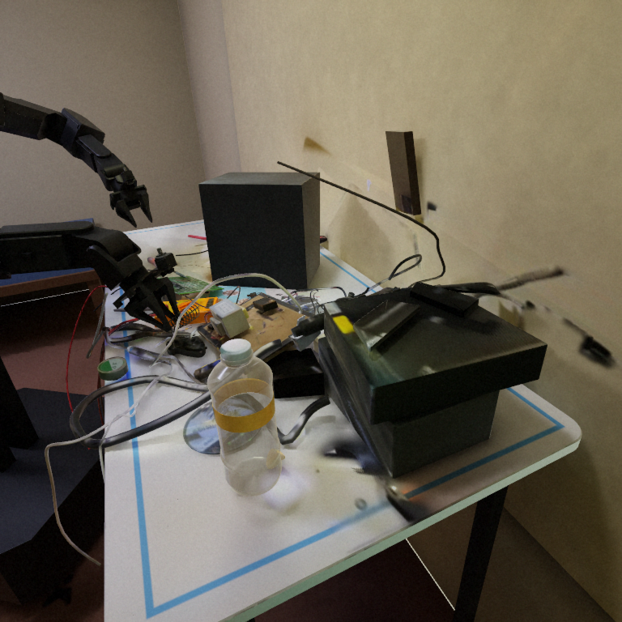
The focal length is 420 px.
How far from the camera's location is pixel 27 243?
0.732m

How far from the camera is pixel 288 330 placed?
75.6 cm

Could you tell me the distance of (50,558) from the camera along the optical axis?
3.779 feet

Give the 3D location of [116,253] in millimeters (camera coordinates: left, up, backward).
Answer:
(349, 104, -754)

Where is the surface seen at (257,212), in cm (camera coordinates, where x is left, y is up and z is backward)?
(12.6, 23.3, -99.6)

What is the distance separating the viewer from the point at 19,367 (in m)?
2.242

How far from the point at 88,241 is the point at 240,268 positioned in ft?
1.294

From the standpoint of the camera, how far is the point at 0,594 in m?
1.144

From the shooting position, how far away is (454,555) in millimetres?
1059

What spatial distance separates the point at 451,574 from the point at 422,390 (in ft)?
2.852

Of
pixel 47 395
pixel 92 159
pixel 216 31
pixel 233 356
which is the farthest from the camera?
pixel 216 31

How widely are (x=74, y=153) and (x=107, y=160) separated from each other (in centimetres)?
17.2

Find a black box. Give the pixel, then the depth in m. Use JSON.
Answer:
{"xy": [474, 356], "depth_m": 0.524}

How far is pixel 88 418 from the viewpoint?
4.881 feet

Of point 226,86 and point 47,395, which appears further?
point 226,86

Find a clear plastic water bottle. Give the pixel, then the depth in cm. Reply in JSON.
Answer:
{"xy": [239, 381], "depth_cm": 46.1}

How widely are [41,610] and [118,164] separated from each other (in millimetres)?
1268

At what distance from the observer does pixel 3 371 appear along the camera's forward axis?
1268mm

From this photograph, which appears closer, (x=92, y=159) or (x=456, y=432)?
(x=456, y=432)
